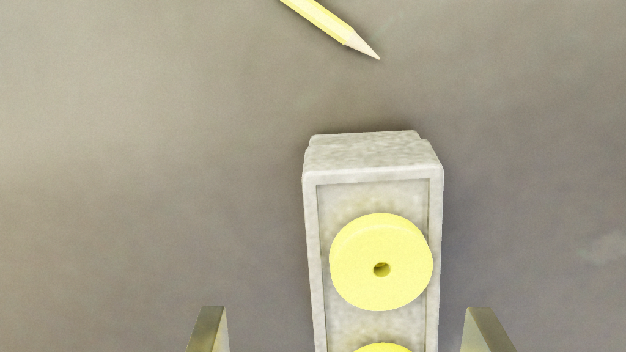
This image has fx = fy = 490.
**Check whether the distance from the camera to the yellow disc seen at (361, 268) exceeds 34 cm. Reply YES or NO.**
NO.

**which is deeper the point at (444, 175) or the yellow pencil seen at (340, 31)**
The point at (444, 175).

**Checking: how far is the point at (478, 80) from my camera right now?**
About 21.3 cm.

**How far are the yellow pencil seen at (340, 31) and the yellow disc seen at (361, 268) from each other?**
About 9.5 cm.

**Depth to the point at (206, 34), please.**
About 20.6 cm.

